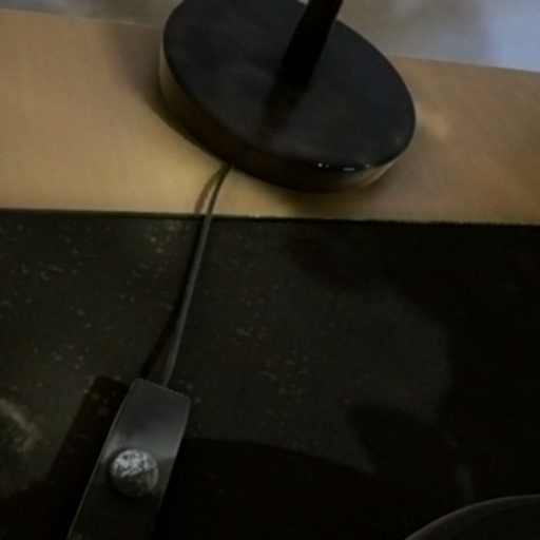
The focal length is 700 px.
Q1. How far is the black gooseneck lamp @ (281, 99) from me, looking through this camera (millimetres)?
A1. Close to 293 millimetres.

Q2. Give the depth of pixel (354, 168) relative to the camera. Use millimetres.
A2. About 284 millimetres.

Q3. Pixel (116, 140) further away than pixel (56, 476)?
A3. Yes

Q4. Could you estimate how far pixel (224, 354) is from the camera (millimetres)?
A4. 226 millimetres, roughly.

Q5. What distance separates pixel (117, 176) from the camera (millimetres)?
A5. Its depth is about 262 millimetres.

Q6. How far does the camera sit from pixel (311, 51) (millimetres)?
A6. Looks like 295 millimetres.

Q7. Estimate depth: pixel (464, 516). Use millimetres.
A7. Roughly 126 millimetres.

